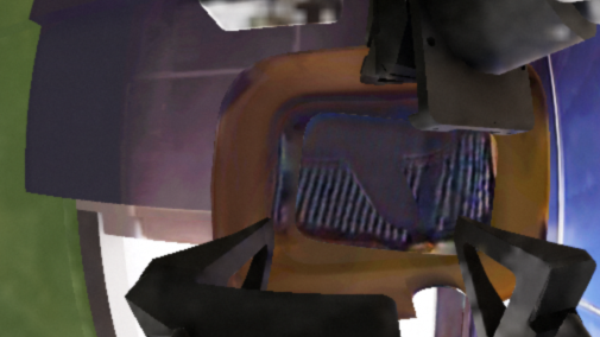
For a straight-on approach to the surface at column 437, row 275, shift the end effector 5.5 cm right and 7.1 cm down.
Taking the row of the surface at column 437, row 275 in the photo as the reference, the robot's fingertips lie above it.
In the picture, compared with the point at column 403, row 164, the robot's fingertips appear lower.
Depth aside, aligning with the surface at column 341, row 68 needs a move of 1.3 cm left and 6.6 cm up.
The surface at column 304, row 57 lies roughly 10.1 cm from the fingertips.
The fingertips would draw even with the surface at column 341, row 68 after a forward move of 7.9 cm.
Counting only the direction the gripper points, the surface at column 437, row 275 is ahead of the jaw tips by 3.9 cm.
